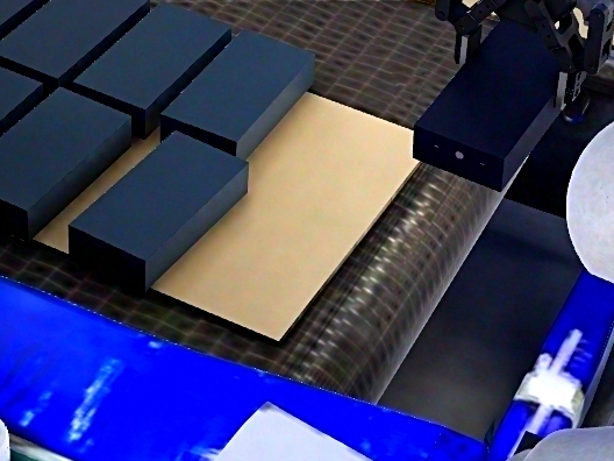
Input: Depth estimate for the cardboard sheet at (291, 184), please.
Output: 156 cm
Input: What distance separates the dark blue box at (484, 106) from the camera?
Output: 136 cm
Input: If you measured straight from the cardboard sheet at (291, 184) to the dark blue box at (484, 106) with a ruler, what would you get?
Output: 26 cm
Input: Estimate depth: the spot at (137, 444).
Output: 131 cm
